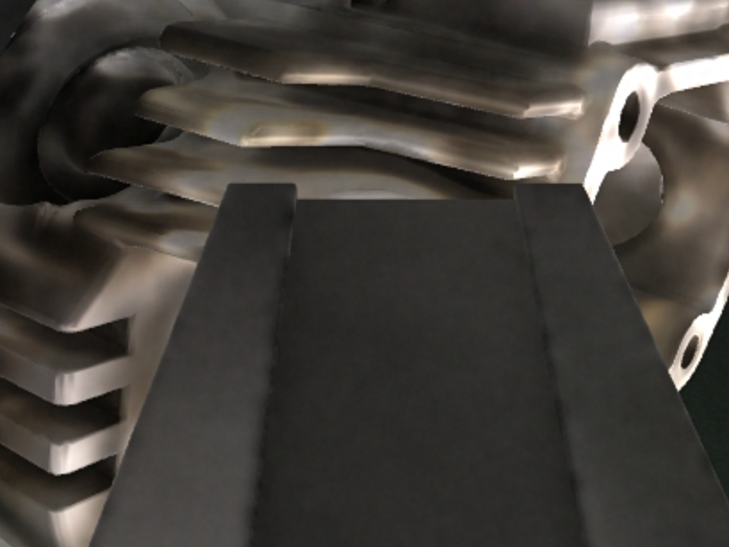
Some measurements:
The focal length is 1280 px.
Estimate the distance between the camera and the surface at x=88, y=357. Answer in a sentence.
The surface at x=88, y=357 has a depth from the camera of 182 mm.

From where the camera stands, is the surface at x=173, y=244 or the surface at x=6, y=66 closer? Answer in a sentence.
Depth-wise, of the surface at x=173, y=244 and the surface at x=6, y=66, the nearer is the surface at x=173, y=244.

Estimate how far the surface at x=173, y=244 lies from the surface at x=6, y=66 in the physical scene. Answer in a sentence.
distance from the surface at x=6, y=66 to the surface at x=173, y=244 is roughly 55 mm

